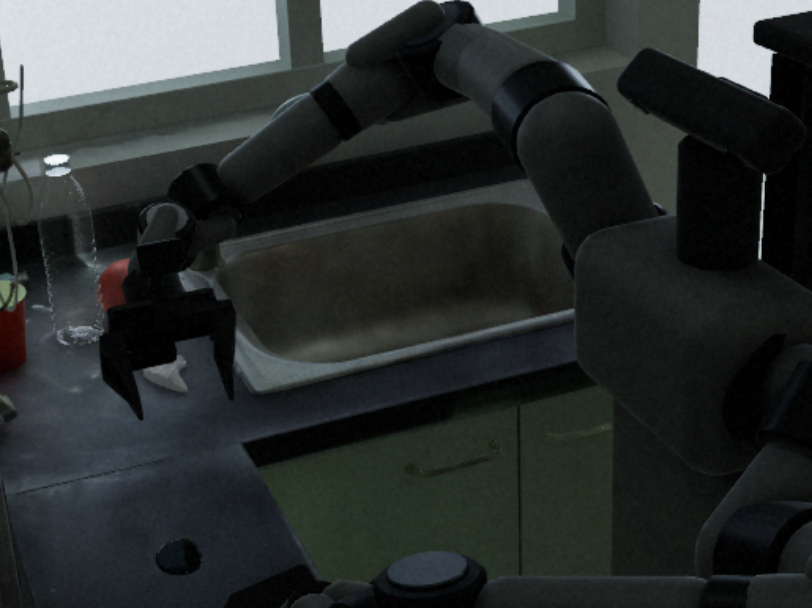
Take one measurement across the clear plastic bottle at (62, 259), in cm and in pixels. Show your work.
Physical size ≈ 5.9 cm
Edge pixels: (44, 262), (96, 256)
Size in pixels = √((96 − 44)² + (262 − 256)²) = 52 px
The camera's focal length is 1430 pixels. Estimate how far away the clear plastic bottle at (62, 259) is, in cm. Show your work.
Depth = focal length × physical size / size in pixels = 1430 × 5.9 / 52 = 162.2 cm
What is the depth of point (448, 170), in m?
2.009
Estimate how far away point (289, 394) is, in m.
1.505
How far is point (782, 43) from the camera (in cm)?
105.0
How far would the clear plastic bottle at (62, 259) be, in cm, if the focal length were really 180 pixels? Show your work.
Depth = focal length × physical size / size in pixels = 180 × 5.9 / 52 = 20.4 cm
